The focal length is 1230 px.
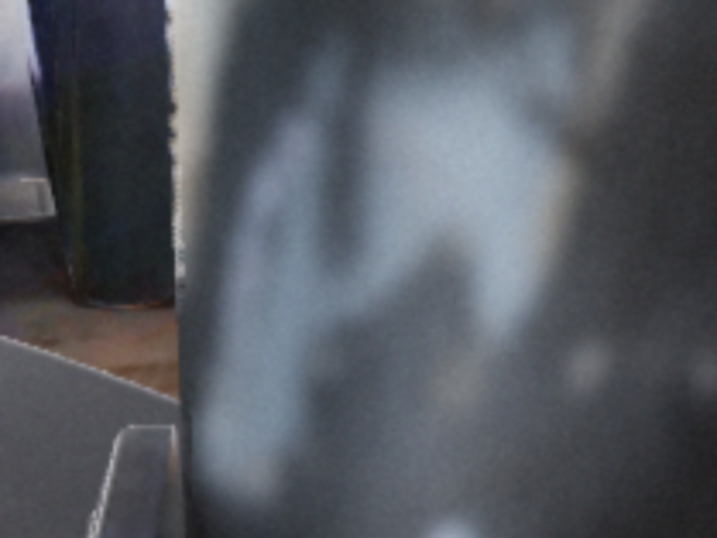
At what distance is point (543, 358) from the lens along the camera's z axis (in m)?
0.089

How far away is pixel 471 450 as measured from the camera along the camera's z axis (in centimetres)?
9.5

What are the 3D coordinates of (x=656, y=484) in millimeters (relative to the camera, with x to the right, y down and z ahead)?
(23, 17, 93)

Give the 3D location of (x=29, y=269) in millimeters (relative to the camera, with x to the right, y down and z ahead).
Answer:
(-531, 1, 1978)

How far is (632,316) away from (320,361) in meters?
0.026

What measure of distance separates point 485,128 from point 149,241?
5.861 ft

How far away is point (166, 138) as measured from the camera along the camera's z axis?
1.799 m

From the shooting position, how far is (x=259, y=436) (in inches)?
4.26

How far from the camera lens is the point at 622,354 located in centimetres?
8.8

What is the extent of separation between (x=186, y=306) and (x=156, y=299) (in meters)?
1.788

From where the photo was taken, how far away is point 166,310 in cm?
187.4

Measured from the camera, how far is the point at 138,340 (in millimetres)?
1790

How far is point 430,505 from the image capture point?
0.323 feet

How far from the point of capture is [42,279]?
1.949 m

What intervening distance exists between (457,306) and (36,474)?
0.194 metres

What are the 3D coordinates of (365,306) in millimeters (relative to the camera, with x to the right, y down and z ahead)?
(1, 3, 94)
